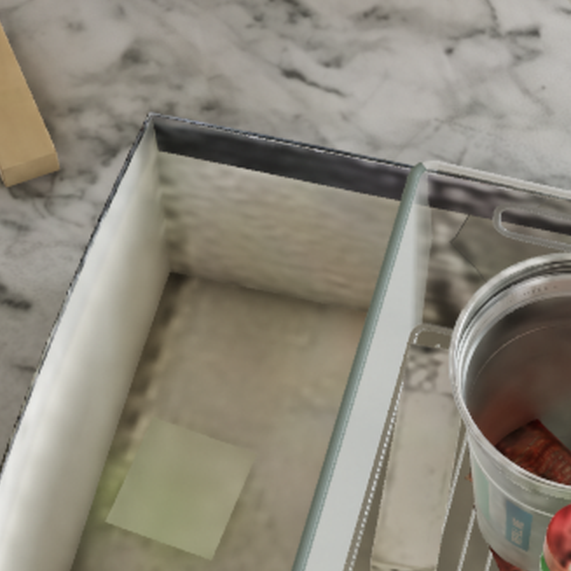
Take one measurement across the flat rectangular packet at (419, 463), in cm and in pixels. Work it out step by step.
Actual span: about 2.5 cm
Edge pixels: (389, 459), (452, 469)
Span in the image = sqrt((452 - 389)^2 + (469 - 459)^2) = 64 px
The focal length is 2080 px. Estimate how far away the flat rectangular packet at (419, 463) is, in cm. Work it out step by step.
Distance from the camera = focal length * actual span / span in the image = 2080 * 2.5 / 64 = 81.2 cm
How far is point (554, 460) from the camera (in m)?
0.816
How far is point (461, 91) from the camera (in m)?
0.932
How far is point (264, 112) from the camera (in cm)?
91.9
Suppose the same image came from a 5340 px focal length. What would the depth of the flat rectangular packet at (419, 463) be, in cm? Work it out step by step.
Distance from the camera = focal length * actual span / span in the image = 5340 * 2.5 / 64 = 208.6 cm
